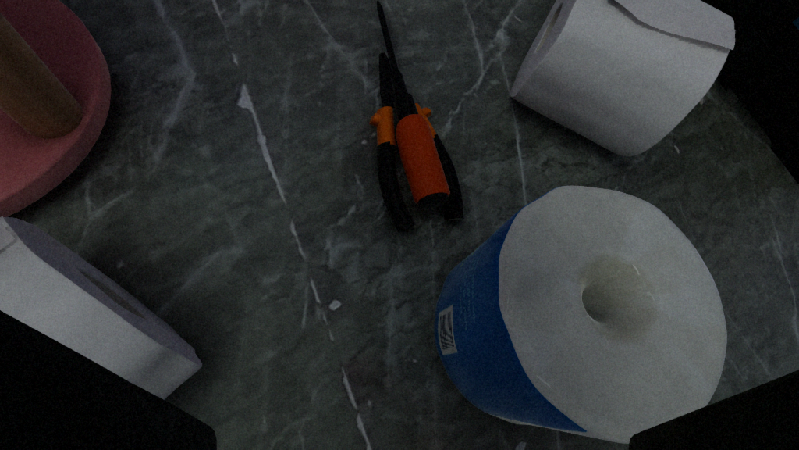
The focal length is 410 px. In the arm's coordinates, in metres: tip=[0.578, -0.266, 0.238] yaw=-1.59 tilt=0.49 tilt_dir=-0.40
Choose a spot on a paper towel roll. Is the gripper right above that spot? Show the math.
Paper towel roll: at (626, 328)
Going straight down, the gripper lands at: (343, 389)
Error right in the image ≈ 0.115 m
Error up in the image ≈ 0.026 m
Image right, in the arm's axes = (cos(yaw), sin(yaw)) = (cos(-1.59), sin(-1.59)) = (-0.019, -1.000)
Image up, in the arm's axes = (-sin(yaw), cos(yaw)) = (1.000, -0.019)
Move = error right × image right + error up × image up = 0.115 × (-0.019, -1.000) + 0.026 × (1.000, -0.019) = (0.024, -0.115) m
New position = tip + move = (0.578, -0.266) + (0.024, -0.115) = (0.602, -0.381) m
Distance to move = √(0.024² + (-0.115)²) = 0.117 m
Lined up (within 0.02 m)? 0.117 ≥ 0.02, so no
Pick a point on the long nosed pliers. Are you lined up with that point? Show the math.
Long nosed pliers: at (387, 187)
Going straight down, the gripper lands at: (343, 389)
Error right in the image ≈ 0.022 m
Error up in the image ≈ 0.128 m
Image right, in the arm's axes = (cos(yaw), sin(yaw)) = (cos(-1.59), sin(-1.59)) = (-0.019, -1.000)
Image up, in the arm's axes = (-sin(yaw), cos(yaw)) = (1.000, -0.019)
Move = error right × image right + error up × image up = 0.022 × (-0.019, -1.000) + 0.128 × (1.000, -0.019) = (0.128, -0.024) m
New position = tip + move = (0.578, -0.266) + (0.128, -0.024) = (0.706, -0.290) m
Distance to move = √(0.128² + (-0.024)²) = 0.130 m
Lined up (within 0.02 m)? 0.130 ≥ 0.02, so no
